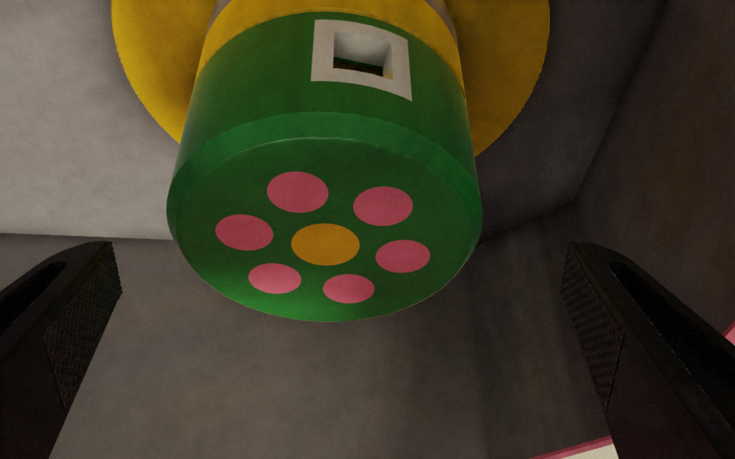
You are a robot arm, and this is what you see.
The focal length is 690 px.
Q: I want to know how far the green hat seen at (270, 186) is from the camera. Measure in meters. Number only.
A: 0.100
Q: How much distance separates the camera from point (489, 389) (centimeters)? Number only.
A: 16.9
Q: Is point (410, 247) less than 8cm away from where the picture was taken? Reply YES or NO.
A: NO
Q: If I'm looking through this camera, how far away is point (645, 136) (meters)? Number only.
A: 0.142
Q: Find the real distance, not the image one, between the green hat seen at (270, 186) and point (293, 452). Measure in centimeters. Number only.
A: 8.1
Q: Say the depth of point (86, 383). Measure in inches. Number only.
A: 6.4
